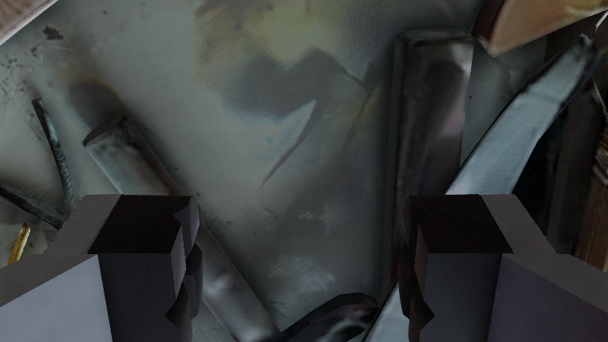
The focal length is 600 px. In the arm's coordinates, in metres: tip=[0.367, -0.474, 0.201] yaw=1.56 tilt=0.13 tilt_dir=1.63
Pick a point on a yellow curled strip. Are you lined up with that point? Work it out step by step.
Yellow curled strip: pixel (24, 231)
Spot straight below the gripper: (247, 8)
Gap right in the picture: about -0.106 m
Gap up in the picture: about -0.098 m
Picture right, in the arm's axes = (cos(yaw), sin(yaw)) = (cos(1.56), sin(1.56)) = (0.011, 1.000)
Picture up, in the arm's axes = (-sin(yaw), cos(yaw)) = (-1.000, 0.011)
Move = gap right * picture right + gap up * picture up = -0.106 * (0.011, 1.000) + (-0.098) * (-1.000, 0.011) = (0.097, -0.107) m
Target = tip + move = (0.367, -0.474) + (0.097, -0.107) = (0.464, -0.581) m
Length of the move = sqrt(0.097^2 + (-0.107)^2) = 0.144 m
Lined up (within 0.02 m)? 0.144 >= 0.02, so no
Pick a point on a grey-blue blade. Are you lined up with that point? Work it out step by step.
Grey-blue blade: pixel (542, 100)
Spot straight below the gripper: (247, 8)
Gap right in the picture: about 0.127 m
Gap up in the picture: about -0.039 m
Picture right, in the arm's axes = (cos(yaw), sin(yaw)) = (cos(1.56), sin(1.56)) = (0.011, 1.000)
Picture up, in the arm's axes = (-sin(yaw), cos(yaw)) = (-1.000, 0.011)
Move = gap right * picture right + gap up * picture up = 0.127 * (0.011, 1.000) + (-0.039) * (-1.000, 0.011) = (0.040, 0.127) m
Target = tip + move = (0.367, -0.474) + (0.040, 0.127) = (0.407, -0.347) m
Length of the move = sqrt(0.040^2 + 0.127^2) = 0.133 m
Lined up (within 0.02 m)? 0.133 >= 0.02, so no
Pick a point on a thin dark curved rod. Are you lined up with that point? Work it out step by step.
Thin dark curved rod: pixel (51, 138)
Spot straight below the gripper: (247, 8)
Gap right in the picture: about -0.086 m
Gap up in the picture: about -0.052 m
Picture right, in the arm's axes = (cos(yaw), sin(yaw)) = (cos(1.56), sin(1.56)) = (0.011, 1.000)
Picture up, in the arm's axes = (-sin(yaw), cos(yaw)) = (-1.000, 0.011)
Move = gap right * picture right + gap up * picture up = -0.086 * (0.011, 1.000) + (-0.052) * (-1.000, 0.011) = (0.051, -0.087) m
Target = tip + move = (0.367, -0.474) + (0.051, -0.087) = (0.418, -0.561) m
Length of the move = sqrt(0.051^2 + (-0.087)^2) = 0.101 m
Lined up (within 0.02 m)? 0.101 >= 0.02, so no
